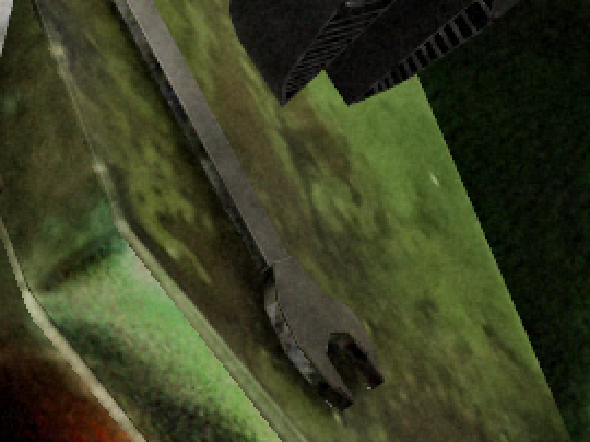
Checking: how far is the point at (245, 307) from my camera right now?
4.1 ft
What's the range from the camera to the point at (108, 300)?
4.1 ft
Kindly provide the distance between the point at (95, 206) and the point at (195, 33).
0.3 ft
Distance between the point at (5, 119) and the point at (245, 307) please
0.3 ft
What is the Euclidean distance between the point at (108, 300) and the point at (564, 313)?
0.6 ft
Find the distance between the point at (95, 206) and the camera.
4.1 ft
